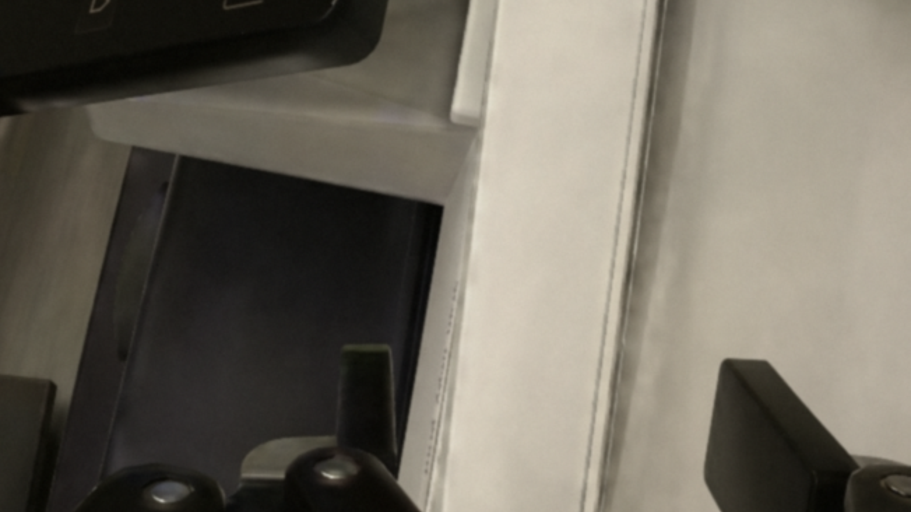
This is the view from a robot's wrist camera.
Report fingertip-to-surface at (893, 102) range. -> 174 millimeters
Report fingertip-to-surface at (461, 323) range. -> 69 millimeters
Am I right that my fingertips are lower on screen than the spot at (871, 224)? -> yes
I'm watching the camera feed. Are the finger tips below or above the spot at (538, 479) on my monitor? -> above
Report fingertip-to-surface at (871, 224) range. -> 146 millimeters
